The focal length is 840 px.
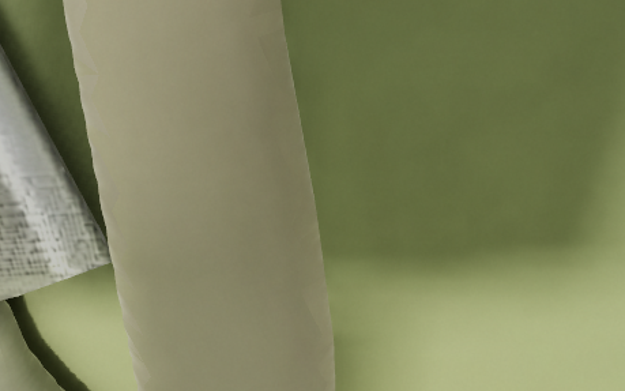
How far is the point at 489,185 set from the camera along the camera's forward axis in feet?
0.55

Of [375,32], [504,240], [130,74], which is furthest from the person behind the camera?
[504,240]

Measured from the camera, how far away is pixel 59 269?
159 mm

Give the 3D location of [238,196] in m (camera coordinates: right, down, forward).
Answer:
(-0.007, 0.000, 0.080)

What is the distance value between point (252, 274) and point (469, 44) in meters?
0.08

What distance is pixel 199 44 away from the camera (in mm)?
71

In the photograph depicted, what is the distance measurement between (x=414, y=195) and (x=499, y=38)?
3.4 cm

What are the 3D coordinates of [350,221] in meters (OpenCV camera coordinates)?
(0.008, 0.005, 0.169)

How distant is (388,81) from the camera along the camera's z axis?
0.15 metres

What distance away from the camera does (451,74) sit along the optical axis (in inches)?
5.99

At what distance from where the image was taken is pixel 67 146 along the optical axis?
155mm

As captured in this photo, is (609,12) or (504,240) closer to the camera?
(609,12)

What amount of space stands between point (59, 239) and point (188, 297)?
0.08 metres

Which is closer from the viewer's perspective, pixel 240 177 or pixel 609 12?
pixel 240 177

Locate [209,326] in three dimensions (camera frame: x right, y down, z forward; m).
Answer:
(-0.011, 0.014, 0.089)

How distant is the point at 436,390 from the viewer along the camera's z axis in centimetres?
20.0

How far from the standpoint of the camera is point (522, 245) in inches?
6.93

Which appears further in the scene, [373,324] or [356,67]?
[373,324]

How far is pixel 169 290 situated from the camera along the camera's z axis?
0.283 ft

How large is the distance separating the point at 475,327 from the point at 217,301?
0.11m

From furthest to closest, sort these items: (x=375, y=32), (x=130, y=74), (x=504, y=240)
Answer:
(x=504, y=240) > (x=375, y=32) > (x=130, y=74)

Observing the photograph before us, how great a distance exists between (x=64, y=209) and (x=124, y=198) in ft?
0.25

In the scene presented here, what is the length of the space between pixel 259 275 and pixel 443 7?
76 mm
